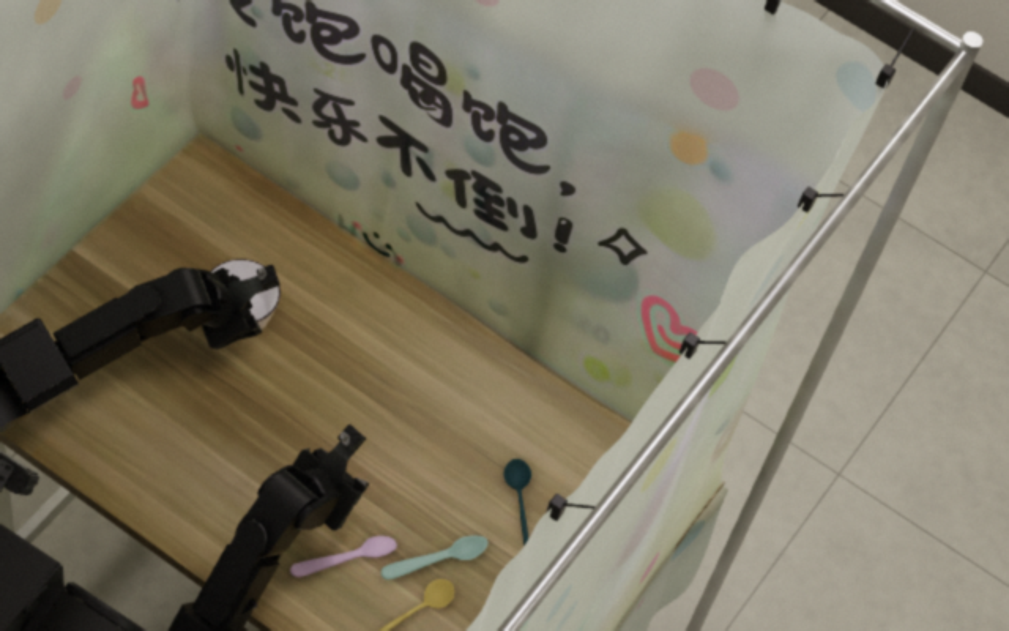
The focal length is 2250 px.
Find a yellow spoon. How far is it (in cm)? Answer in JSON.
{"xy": [434, 595], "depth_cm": 315.1}
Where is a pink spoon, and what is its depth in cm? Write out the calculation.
Position in the image: (379, 549)
Edges: (291, 574), (393, 540)
Apparent size = sqrt((393 - 291)^2 + (574 - 540)^2) = 108 px
True size ≈ 15.4 cm
Distance from the camera = focal length * true size / apparent size = 2250 * 15.4 / 108 = 320.8 cm
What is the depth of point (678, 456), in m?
2.74
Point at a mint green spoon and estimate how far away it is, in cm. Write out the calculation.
Position in the image: (469, 552)
Edges: (381, 569), (486, 543)
Apparent size = sqrt((486 - 381)^2 + (569 - 543)^2) = 108 px
True size ≈ 15.6 cm
Distance from the camera = focal length * true size / apparent size = 2250 * 15.6 / 108 = 325.0 cm
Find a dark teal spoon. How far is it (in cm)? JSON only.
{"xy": [513, 469], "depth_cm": 327.1}
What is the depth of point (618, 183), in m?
2.97
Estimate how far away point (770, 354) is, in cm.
435.2
